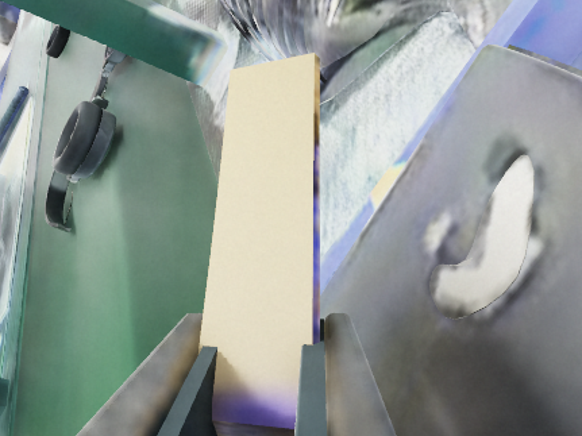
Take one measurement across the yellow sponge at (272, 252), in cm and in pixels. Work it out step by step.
True span ≈ 1.6 cm
Endpoints: (210, 252), (320, 252)
Span in the image = 320 − 210 = 110 px
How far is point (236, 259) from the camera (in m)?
0.101
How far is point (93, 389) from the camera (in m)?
0.632
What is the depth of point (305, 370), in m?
0.081
